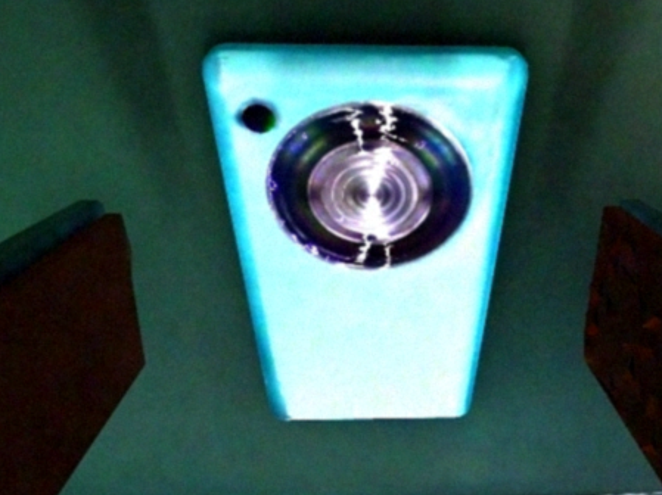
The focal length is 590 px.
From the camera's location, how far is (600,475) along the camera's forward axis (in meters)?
0.193

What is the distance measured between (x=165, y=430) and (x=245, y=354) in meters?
0.045

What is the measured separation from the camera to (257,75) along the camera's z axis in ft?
0.324

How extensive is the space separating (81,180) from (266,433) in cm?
9.6

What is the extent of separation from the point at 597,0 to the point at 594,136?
26 mm

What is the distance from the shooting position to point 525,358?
15.4 cm

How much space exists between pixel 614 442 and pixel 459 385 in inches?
2.74

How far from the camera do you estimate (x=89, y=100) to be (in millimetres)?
112

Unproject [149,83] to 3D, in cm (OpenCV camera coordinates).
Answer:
(-3.2, -2.9, 10.9)

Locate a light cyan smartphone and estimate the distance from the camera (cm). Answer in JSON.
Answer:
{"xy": [372, 286], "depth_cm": 12.9}

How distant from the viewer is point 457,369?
0.147m

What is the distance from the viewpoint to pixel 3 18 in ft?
0.339

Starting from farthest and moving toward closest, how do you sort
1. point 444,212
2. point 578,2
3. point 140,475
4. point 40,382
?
point 140,475 > point 444,212 > point 578,2 > point 40,382

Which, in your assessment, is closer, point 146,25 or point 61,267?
point 61,267

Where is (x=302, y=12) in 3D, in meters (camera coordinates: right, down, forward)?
(-0.004, -0.039, 0.098)

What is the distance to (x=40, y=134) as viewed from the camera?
118 millimetres

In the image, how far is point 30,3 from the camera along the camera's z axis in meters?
0.101

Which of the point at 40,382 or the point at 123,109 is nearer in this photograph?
the point at 40,382
